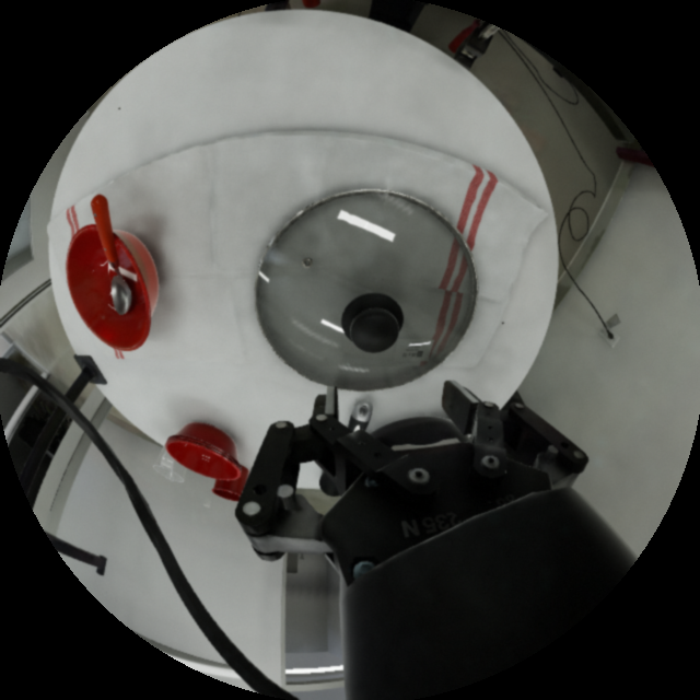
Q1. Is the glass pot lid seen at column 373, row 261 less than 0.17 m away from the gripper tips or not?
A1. Yes

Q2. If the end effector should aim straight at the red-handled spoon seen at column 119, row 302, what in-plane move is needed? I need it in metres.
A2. Left by 0.329 m, up by 0.074 m

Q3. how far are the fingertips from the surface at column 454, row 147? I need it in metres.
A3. 0.231 m

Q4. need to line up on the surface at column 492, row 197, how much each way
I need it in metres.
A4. Right by 0.115 m, up by 0.167 m

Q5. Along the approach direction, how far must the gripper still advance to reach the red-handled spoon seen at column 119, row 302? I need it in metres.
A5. 0.097 m

